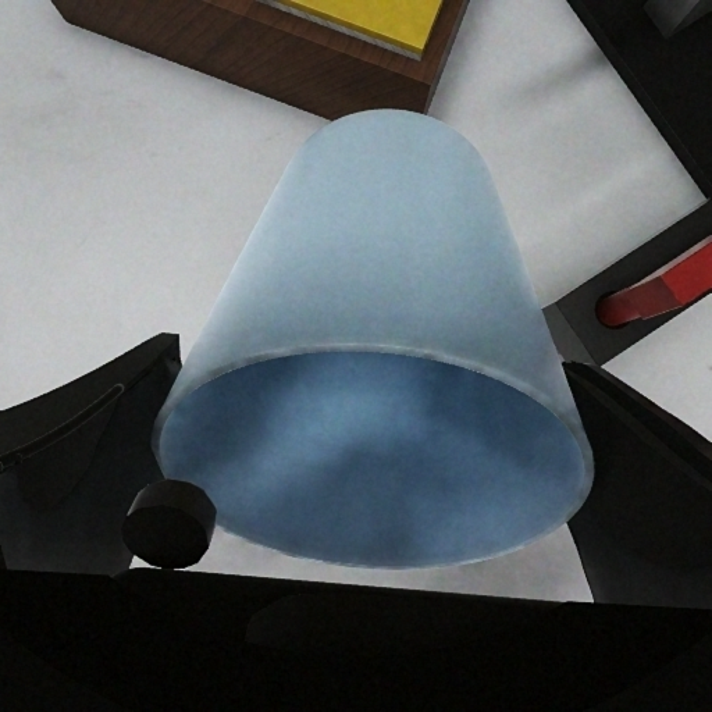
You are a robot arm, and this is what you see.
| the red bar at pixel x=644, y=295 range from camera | 6 inches. |
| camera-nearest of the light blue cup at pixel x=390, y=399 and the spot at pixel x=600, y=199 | The light blue cup at pixel x=390, y=399. |
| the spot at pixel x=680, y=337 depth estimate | 8 inches. |
